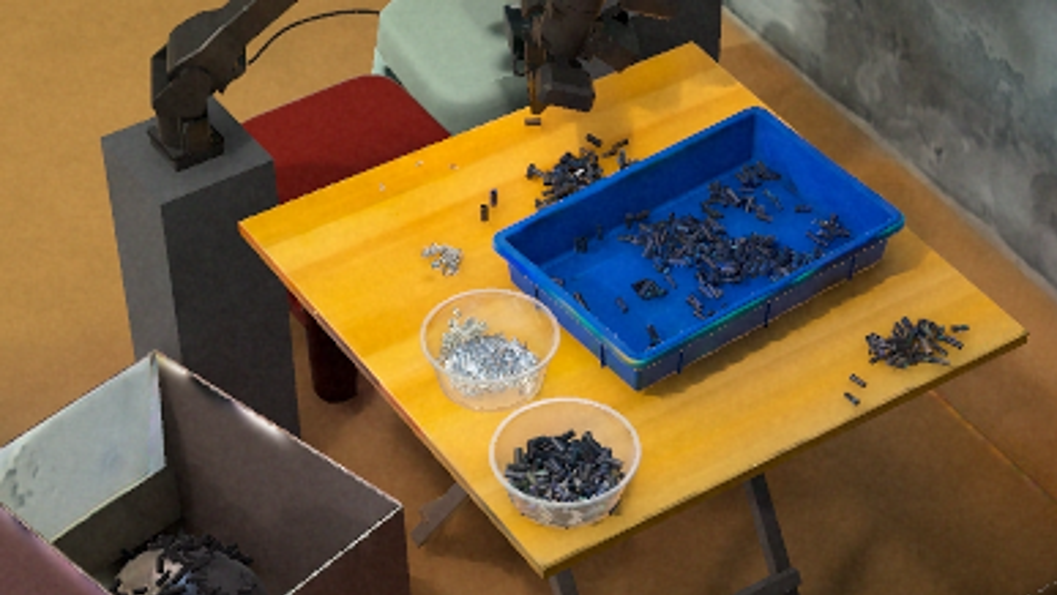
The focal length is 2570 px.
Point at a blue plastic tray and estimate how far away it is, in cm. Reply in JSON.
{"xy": [555, 225], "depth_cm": 270.2}
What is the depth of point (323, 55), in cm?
378.3
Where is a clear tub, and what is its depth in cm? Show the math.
Location: (479, 397)
Endpoints: (420, 350), (556, 350)
Apparent size = 556 - 420 = 136 px
Actual size ≈ 13.9 cm
Distance from the camera = focal length · actual size / apparent size = 2570 · 13.9 / 136 = 262.7 cm
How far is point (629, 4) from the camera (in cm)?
276.5
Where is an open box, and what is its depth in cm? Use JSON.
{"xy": [184, 457], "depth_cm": 302.1}
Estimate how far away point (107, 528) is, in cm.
301.4
